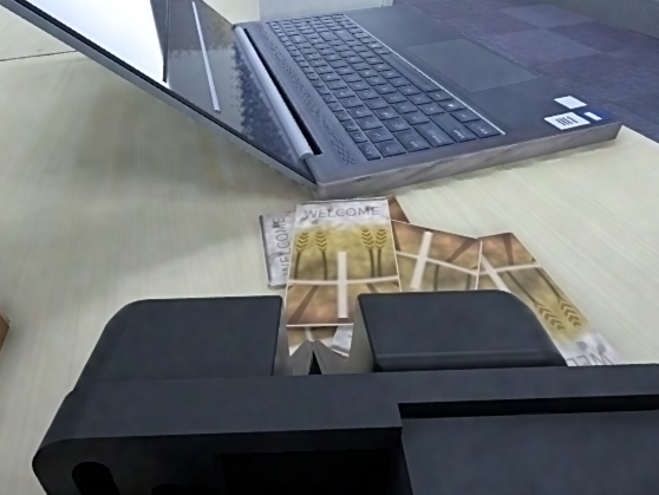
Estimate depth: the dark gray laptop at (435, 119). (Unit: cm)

About 30.0cm from the camera.

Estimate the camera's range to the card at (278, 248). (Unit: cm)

Its depth is about 22.8cm.

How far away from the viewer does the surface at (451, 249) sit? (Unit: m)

It's roughly 0.221m from the lens.

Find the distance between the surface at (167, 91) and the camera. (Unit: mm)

Around 178mm.

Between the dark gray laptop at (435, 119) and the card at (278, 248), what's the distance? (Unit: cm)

Best guess: 15.9cm.

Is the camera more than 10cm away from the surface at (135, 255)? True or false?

True

